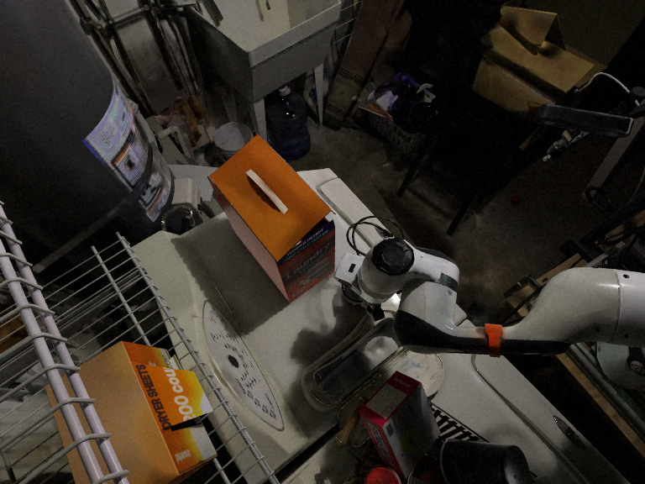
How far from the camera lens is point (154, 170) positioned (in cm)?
107.6

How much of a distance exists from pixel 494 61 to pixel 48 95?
1840 mm

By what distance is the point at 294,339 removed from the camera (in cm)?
89.4

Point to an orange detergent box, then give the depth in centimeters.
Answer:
(305, 255), 77.3 centimeters

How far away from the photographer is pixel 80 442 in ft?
0.64

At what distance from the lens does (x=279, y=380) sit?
847mm

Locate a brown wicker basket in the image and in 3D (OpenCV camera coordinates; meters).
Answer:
(352, 422), at (0.059, 0.354, 0.679)

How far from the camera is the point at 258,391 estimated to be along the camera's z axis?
775 millimetres

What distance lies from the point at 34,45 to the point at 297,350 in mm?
836

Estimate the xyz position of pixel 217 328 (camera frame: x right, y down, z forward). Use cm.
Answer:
(-25.1, 20.7, 83.0)

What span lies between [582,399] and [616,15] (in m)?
1.76

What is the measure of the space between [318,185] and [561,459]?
0.97 meters

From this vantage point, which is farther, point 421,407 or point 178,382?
point 421,407

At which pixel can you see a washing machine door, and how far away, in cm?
(538,409), 85.5 cm

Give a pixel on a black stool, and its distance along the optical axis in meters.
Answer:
(491, 132), 1.564 meters

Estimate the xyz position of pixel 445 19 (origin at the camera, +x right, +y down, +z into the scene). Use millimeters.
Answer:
(664, -1199, 1865)

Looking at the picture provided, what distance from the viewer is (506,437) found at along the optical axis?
79.2cm

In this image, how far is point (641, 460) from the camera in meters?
0.93

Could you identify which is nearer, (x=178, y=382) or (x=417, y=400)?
(x=178, y=382)

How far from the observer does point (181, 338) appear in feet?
1.96

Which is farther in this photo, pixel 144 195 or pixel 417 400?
pixel 144 195
